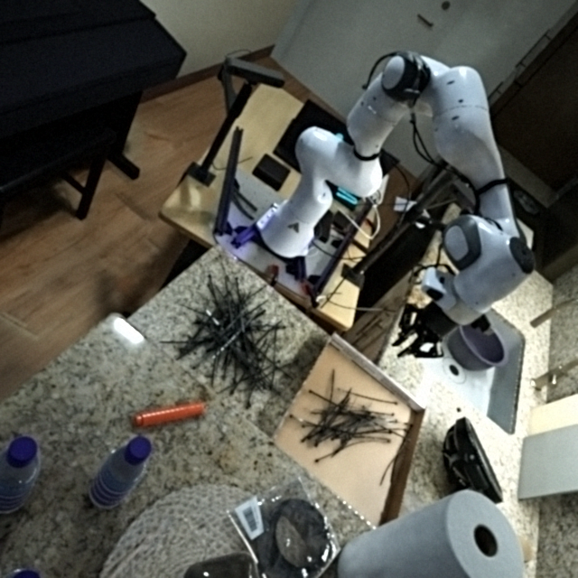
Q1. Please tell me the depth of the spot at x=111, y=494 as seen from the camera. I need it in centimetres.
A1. 72.7 centimetres

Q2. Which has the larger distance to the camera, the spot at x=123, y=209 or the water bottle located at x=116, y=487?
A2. the spot at x=123, y=209

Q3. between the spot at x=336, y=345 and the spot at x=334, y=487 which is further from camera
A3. the spot at x=336, y=345

